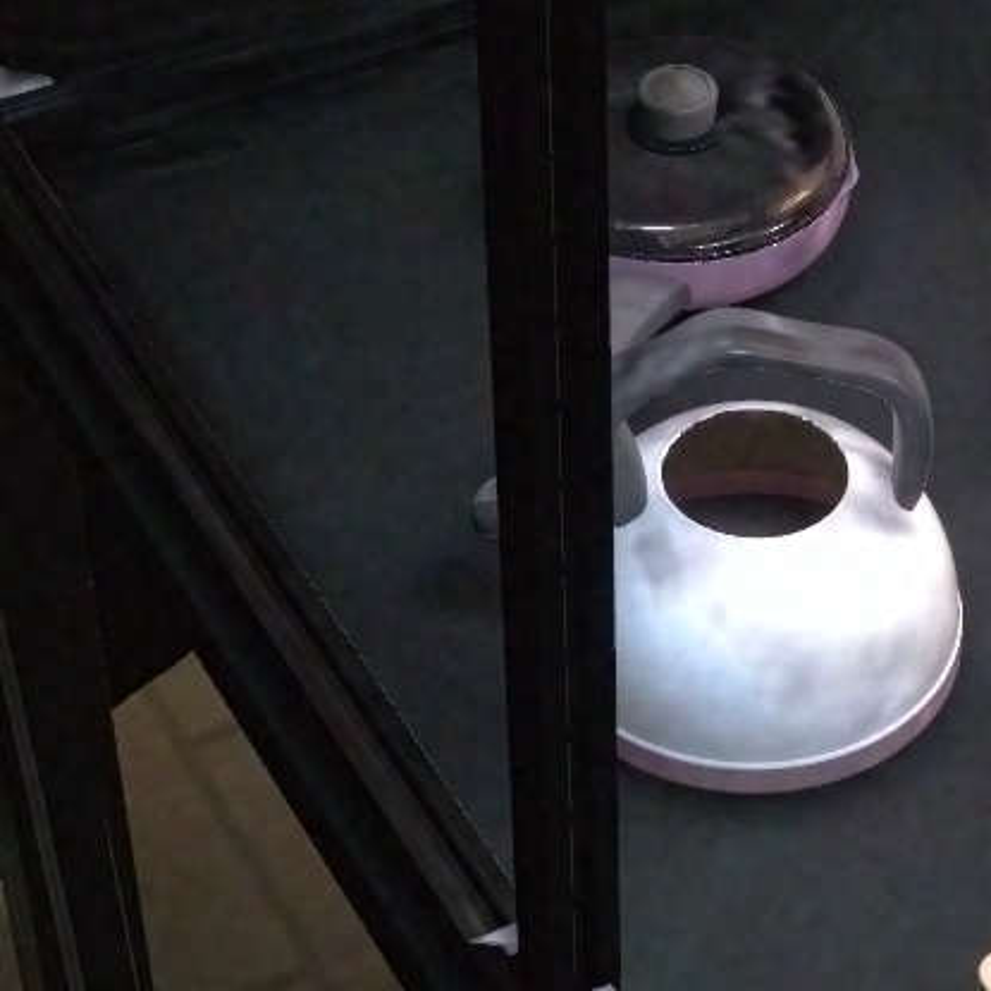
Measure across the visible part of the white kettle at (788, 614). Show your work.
Real span ≈ 13.5 cm
Opposite edges: (783, 317), (791, 789)
Span in pixels = √((791 - 783)² + (789 - 317)²) = 472 px
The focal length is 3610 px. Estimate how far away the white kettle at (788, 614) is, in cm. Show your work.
Distance from the camera = focal length × real span / span in pixels = 3610 × 13.5 / 472 = 103.3 cm
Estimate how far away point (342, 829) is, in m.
1.01
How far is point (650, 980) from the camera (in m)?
0.97
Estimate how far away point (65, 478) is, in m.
1.46
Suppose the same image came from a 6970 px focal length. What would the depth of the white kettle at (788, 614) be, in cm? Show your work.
Distance from the camera = focal length × real span / span in pixels = 6970 × 13.5 / 472 = 199.4 cm
